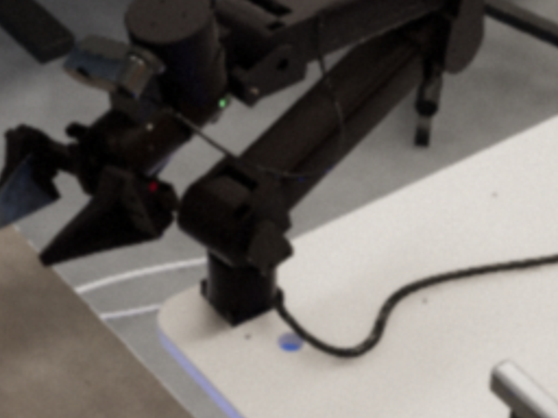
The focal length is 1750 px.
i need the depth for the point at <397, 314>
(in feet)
5.1 ft

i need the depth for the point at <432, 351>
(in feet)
5.0 ft

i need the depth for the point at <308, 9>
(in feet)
4.5 ft

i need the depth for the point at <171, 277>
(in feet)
8.8 ft

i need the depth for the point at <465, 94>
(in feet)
10.0 ft

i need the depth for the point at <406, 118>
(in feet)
9.8 ft

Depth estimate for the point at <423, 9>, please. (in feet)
4.9 ft

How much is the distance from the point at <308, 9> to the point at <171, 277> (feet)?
4.4 ft

